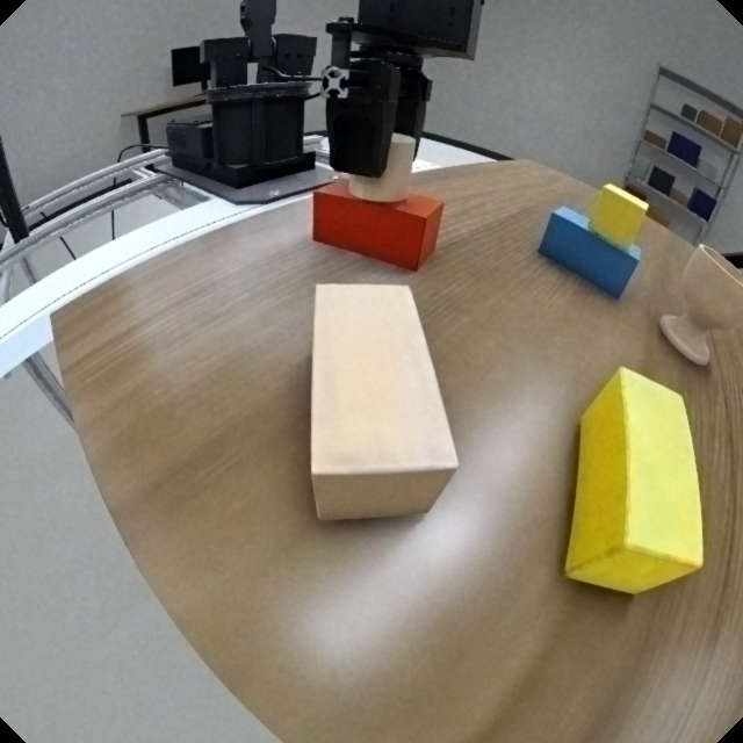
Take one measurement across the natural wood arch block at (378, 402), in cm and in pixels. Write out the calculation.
Physical span ≈ 2.9 cm
Endpoints: (311, 402), (443, 402)
Span in the image = 443 - 311 = 132 px
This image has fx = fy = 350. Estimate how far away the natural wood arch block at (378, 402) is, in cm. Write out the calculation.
Depth = focal length * physical span / span in the image = 350 * 2.9 / 132 = 7.7 cm
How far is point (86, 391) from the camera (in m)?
0.101
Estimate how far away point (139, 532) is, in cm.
7.3
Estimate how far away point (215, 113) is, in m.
0.218
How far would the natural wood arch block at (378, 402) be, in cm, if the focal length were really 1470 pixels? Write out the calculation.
Depth = focal length * physical span / span in the image = 1470 * 2.9 / 132 = 32.3 cm
